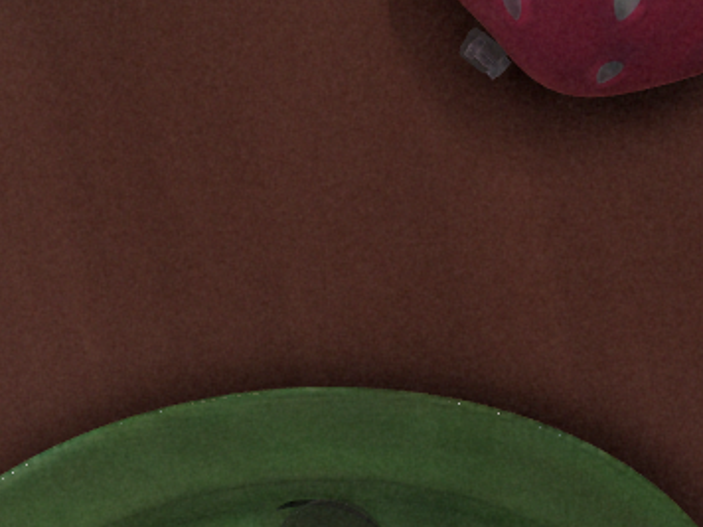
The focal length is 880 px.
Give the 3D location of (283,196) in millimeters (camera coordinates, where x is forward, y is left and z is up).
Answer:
(208, 16, 16)

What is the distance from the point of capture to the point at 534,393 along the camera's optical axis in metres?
0.214

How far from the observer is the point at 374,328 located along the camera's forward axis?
0.213 m

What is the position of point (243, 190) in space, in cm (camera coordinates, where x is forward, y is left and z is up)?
(20.8, 2.5, 1.7)

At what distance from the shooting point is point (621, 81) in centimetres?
17.2

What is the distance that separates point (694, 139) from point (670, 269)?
0.100 ft

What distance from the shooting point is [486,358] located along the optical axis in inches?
8.38

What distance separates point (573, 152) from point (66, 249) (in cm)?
12.2

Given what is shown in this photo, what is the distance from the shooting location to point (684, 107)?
202 millimetres

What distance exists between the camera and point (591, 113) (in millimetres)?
203

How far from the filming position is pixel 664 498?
19.9cm

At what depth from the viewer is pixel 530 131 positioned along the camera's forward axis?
0.204 metres

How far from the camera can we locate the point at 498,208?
0.207 metres

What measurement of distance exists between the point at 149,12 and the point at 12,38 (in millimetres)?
33

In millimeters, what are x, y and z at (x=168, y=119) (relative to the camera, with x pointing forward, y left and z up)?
(206, 43, 34)
